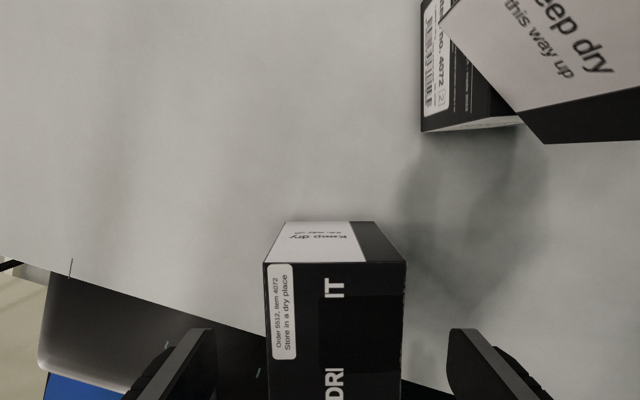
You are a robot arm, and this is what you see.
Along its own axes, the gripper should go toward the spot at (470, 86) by 44 millimeters right and 88 millimeters up.
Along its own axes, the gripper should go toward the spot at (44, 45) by 134 millimeters left and 117 millimeters up.
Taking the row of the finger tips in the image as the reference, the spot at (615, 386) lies below it.
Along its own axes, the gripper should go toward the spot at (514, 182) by 95 millimeters right and 52 millimeters up.
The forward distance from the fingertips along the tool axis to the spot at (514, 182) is 50 millimeters.
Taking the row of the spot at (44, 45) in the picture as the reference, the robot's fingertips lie below it.
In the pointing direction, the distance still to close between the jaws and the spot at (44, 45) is 51 millimeters.
